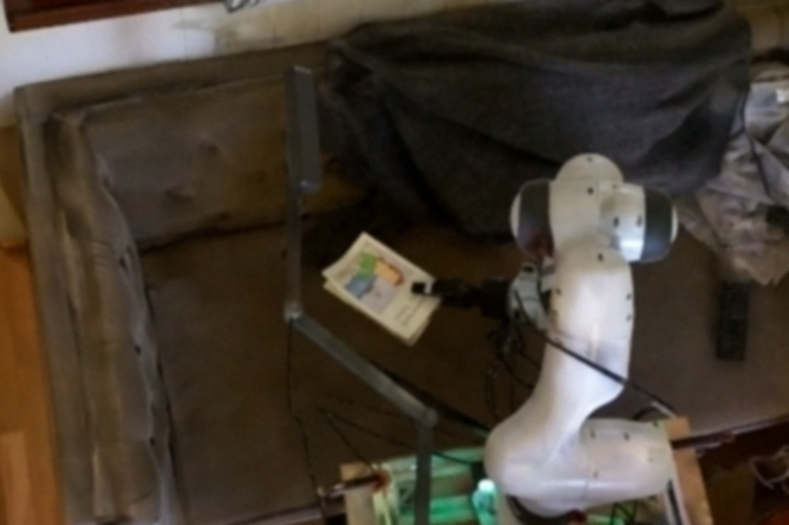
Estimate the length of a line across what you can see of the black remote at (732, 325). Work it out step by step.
Actual size ~ 15.9 cm
Endpoints: (730, 361), (736, 282)
Apparent size = sqrt((736 - 730)**2 + (361 - 282)**2) = 79 px
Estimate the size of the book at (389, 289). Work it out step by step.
Actual size ~ 19.7 cm
Endpoints: (343, 258), (431, 318)
Apparent size = sqrt((431 - 343)**2 + (318 - 258)**2) = 107 px
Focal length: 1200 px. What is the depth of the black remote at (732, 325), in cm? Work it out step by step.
Distance from the camera = focal length * actual size / apparent size = 1200 * 15.9 / 79 = 241.5 cm
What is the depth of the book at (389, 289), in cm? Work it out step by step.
Distance from the camera = focal length * actual size / apparent size = 1200 * 19.7 / 107 = 220.9 cm
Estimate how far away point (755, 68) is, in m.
2.381
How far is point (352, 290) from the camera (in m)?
2.161
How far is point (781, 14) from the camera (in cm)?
236.1
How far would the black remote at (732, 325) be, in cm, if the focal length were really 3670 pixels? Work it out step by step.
Distance from the camera = focal length * actual size / apparent size = 3670 * 15.9 / 79 = 738.6 cm
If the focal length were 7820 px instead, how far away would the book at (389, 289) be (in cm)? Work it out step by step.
Distance from the camera = focal length * actual size / apparent size = 7820 * 19.7 / 107 = 1439.8 cm
